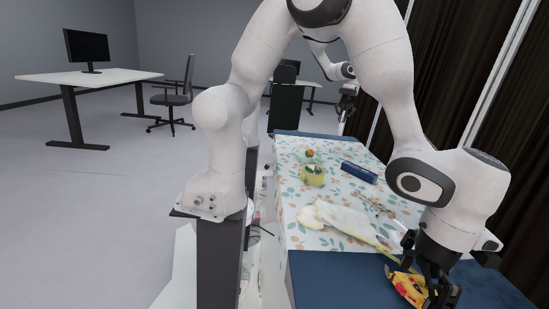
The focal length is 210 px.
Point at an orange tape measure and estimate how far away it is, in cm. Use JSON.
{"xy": [411, 283], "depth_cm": 46.5}
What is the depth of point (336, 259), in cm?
53.6
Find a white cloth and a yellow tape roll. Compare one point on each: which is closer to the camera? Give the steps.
White cloth: pixel (332, 215), depth: about 65.9 cm
Yellow tape roll: pixel (313, 177), depth: about 82.9 cm
Compare the depths: 65.9 < 82.9
Closer to the camera: white cloth
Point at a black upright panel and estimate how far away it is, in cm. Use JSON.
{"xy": [289, 103], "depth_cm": 220.2}
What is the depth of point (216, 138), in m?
0.534
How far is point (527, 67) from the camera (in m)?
0.751
